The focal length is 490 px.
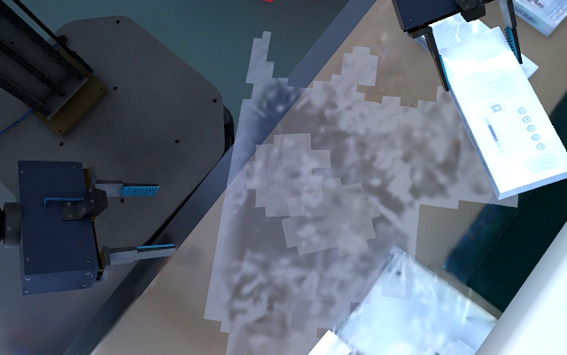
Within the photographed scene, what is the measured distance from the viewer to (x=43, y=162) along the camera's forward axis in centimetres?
60.1

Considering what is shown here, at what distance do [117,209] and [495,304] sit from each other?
85.5 centimetres

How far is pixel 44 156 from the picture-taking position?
1.232m

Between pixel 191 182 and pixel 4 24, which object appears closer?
pixel 4 24

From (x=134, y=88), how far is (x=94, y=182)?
0.693m

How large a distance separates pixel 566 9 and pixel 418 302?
0.552m

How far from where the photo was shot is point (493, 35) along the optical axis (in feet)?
2.158

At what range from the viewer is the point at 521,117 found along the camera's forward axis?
0.610m

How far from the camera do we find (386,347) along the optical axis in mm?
742

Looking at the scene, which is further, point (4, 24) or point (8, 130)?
point (8, 130)

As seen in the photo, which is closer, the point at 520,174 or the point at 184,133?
the point at 520,174

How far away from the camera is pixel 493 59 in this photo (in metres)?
0.646

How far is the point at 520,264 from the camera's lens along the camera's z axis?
764mm

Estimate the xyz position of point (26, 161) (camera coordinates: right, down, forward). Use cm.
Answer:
(-31.3, -1.9, 59.1)

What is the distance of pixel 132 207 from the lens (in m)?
1.178

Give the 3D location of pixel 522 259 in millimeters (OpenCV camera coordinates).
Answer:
(375, 129, 765)

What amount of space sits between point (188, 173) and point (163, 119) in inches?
6.27
